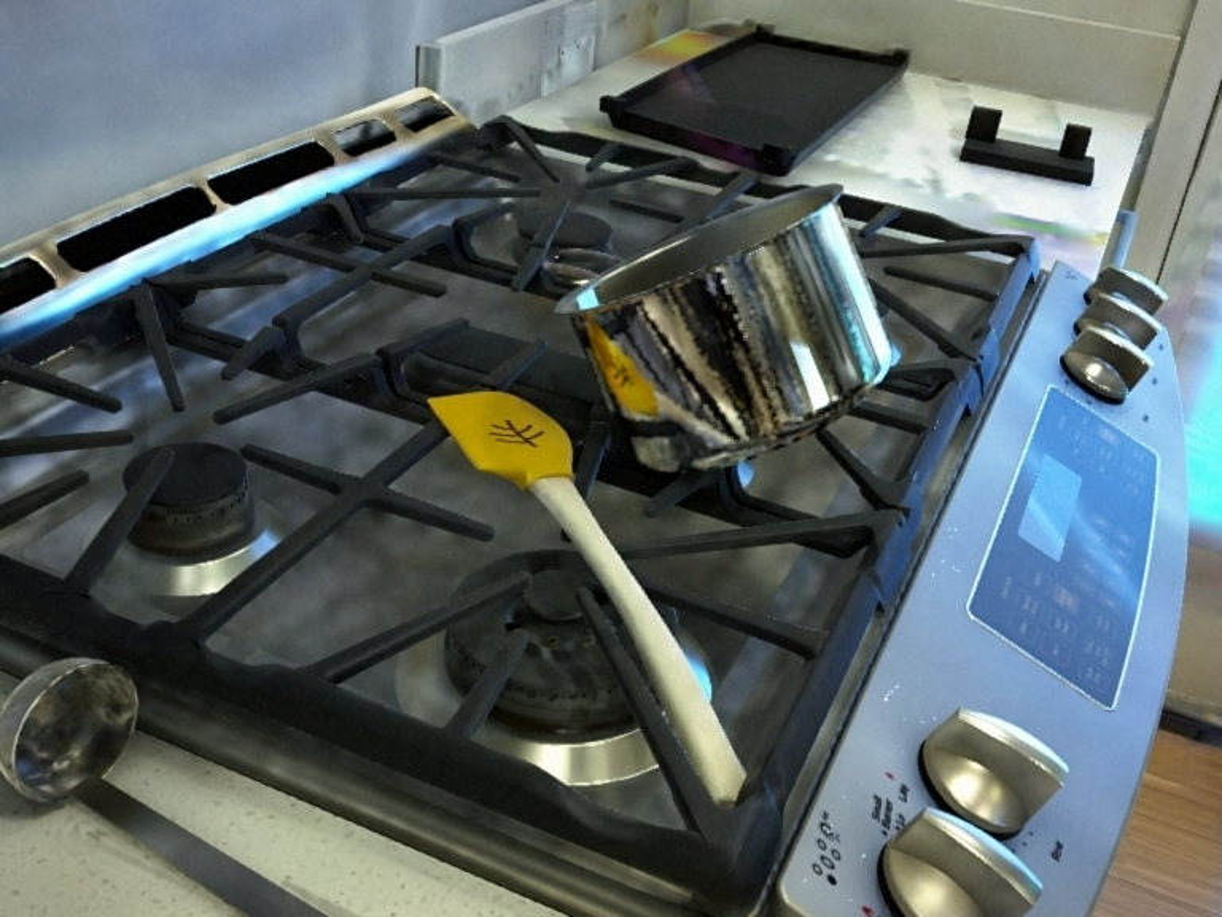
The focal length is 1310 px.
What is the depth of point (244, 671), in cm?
54.8
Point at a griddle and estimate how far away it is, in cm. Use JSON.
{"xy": [745, 105], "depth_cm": 147.2}
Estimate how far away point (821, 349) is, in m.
0.665
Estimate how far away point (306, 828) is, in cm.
53.2
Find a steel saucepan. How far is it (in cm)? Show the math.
Position in the image: (700, 349)
Edges: (591, 372), (874, 299)
Apparent span = sqrt((874 - 591)**2 + (372 - 299)**2) = 292 px
Physical span ~ 15.4 cm
Distance from the camera = focal length * physical span / apparent span = 1310 * 15.4 / 292 = 69.1 cm
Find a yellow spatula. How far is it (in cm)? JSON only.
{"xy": [522, 430], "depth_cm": 72.2}
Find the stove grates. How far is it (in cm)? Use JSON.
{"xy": [718, 877], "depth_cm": 48.0}
